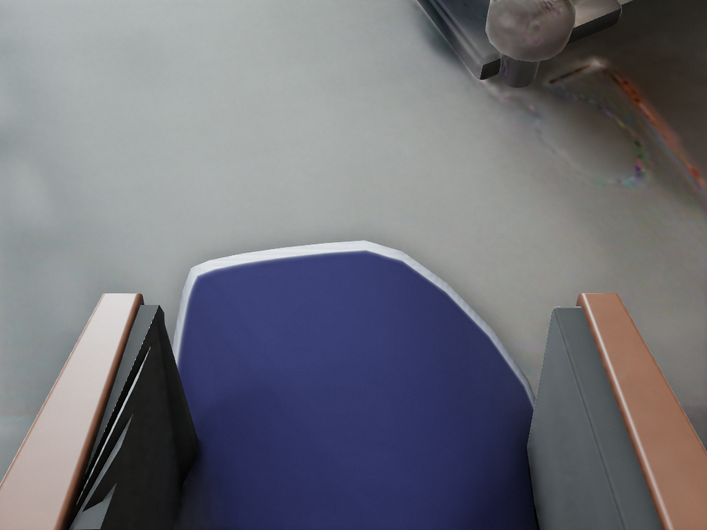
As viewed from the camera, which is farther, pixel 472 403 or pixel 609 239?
pixel 609 239

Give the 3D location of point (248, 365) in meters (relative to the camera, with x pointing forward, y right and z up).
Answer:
(0.102, -0.013, -0.013)

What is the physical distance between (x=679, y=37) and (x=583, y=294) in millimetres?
105

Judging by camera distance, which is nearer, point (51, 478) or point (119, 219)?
point (51, 478)

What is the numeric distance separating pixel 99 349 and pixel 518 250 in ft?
0.282

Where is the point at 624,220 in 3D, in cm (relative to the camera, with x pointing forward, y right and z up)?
(14.9, 5.0, 0.8)

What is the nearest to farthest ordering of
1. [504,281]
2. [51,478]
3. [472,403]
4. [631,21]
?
[51,478] < [472,403] < [504,281] < [631,21]

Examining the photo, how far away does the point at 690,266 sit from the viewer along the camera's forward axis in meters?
0.145

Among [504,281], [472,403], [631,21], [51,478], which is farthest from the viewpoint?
[631,21]

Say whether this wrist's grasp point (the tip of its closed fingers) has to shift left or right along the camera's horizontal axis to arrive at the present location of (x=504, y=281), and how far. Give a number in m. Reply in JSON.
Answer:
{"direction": "right", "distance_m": 0.026}

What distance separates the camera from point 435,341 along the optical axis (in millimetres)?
107

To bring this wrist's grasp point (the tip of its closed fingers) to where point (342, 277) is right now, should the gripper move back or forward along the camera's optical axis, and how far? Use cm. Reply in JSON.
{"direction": "forward", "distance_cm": 1.9}

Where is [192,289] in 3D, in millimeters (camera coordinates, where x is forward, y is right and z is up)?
(117, -23, -4)

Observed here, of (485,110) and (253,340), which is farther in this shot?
(485,110)

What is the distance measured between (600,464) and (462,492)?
0.79 inches

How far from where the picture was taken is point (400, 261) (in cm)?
11.9

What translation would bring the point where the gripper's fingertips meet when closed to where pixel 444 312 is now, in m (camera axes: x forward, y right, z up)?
(0.017, 0.012, 0.008)

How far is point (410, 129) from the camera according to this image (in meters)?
0.159

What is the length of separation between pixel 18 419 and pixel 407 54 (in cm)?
10.1

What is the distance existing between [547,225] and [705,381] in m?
0.038

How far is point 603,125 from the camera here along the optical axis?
0.159 m

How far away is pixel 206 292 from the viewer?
11.5 centimetres

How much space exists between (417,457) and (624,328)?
2.6 cm

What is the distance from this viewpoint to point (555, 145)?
0.157 m

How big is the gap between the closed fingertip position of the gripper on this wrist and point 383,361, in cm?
0.6

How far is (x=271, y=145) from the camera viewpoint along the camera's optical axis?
15.7cm

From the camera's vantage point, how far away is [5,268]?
0.144 m
